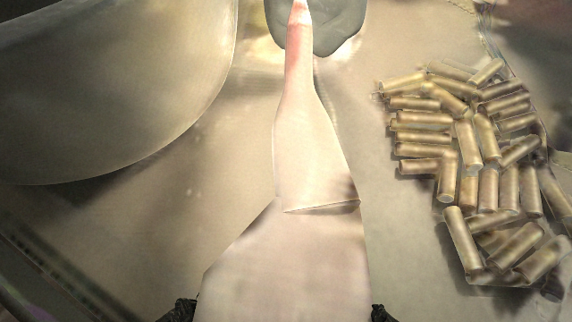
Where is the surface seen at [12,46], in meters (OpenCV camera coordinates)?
(-0.087, -0.036, 0.106)

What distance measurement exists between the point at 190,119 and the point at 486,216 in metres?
0.170

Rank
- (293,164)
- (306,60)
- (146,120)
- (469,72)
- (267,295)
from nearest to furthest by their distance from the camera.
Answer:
(267,295), (293,164), (306,60), (146,120), (469,72)

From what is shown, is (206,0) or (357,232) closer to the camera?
(357,232)

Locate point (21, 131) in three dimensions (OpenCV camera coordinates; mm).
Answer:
(-105, -12, 133)

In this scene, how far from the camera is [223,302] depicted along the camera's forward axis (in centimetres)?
8.7

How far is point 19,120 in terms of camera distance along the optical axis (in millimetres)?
128

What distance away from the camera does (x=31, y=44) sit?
4.28 inches

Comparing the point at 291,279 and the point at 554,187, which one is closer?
the point at 291,279

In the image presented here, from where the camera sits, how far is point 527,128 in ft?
0.672

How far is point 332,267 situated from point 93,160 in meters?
0.138

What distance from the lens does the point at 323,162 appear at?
0.111 meters

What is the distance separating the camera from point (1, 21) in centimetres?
27.3

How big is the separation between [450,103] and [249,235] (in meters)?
0.172

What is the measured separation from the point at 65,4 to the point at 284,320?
11.4cm

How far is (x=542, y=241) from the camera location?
0.167 metres

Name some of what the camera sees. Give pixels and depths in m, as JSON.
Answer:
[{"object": "brass casing", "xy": [480, 129], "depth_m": 0.190}]

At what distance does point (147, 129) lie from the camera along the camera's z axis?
6.84 inches
